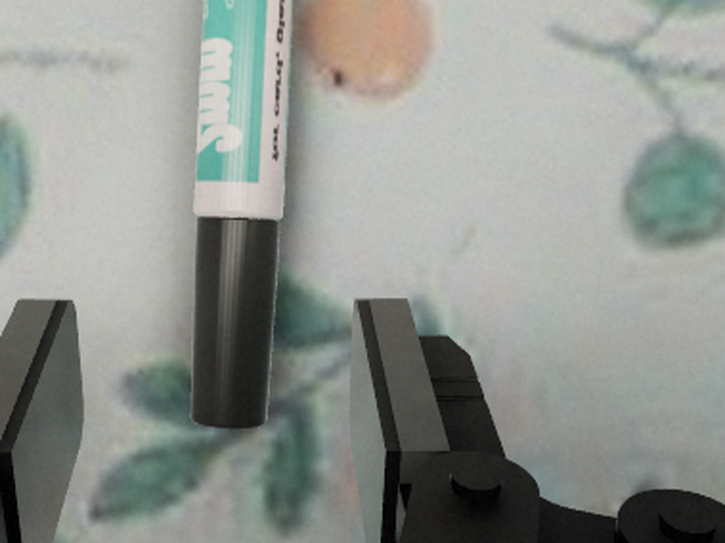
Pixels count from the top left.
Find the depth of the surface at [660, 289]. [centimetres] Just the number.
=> 22.1
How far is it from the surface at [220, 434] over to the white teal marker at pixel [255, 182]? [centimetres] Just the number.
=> 5.0
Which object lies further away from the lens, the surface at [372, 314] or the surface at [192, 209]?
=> surface at [192, 209]
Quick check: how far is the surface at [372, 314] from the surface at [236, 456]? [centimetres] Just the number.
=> 8.2
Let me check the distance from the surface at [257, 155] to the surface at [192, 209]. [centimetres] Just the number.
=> 2.2
